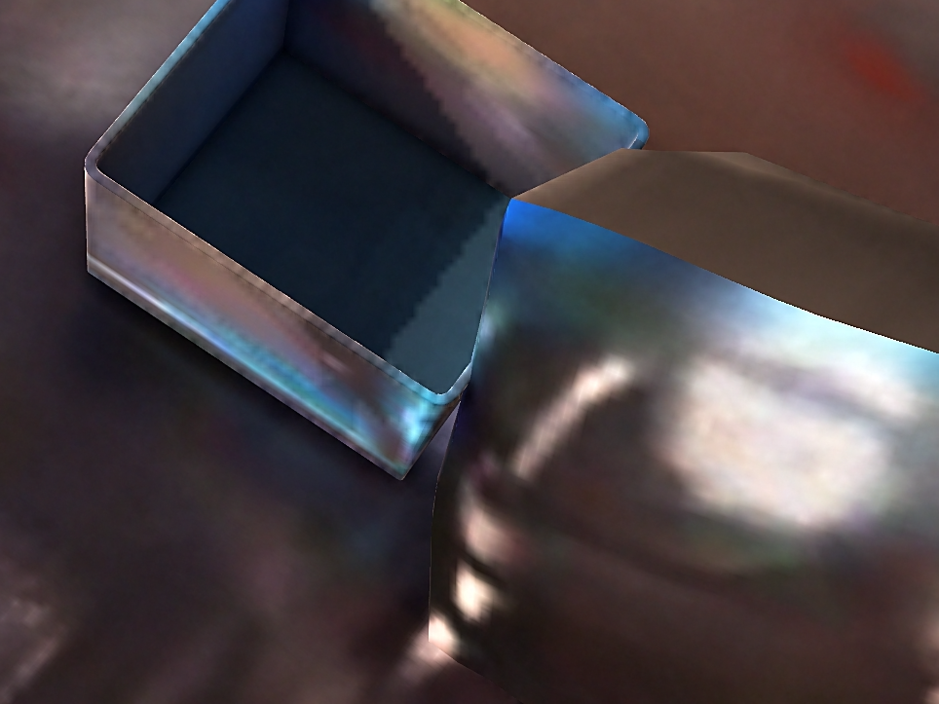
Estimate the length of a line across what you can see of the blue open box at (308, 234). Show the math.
True size ≈ 21.5 cm
Opposite edges: (223, 362), (464, 3)
Size in pixels = √((464 − 223)² + (362 − 3)²) = 432 px
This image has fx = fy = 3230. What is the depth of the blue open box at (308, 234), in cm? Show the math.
Distance from the camera = focal length × true size / size in pixels = 3230 × 21.5 / 432 = 160.8 cm
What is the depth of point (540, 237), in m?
1.485
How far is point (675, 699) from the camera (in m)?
1.552
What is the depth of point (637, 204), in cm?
151.5
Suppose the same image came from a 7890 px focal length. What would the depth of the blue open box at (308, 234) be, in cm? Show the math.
Distance from the camera = focal length × true size / size in pixels = 7890 × 21.5 / 432 = 392.7 cm
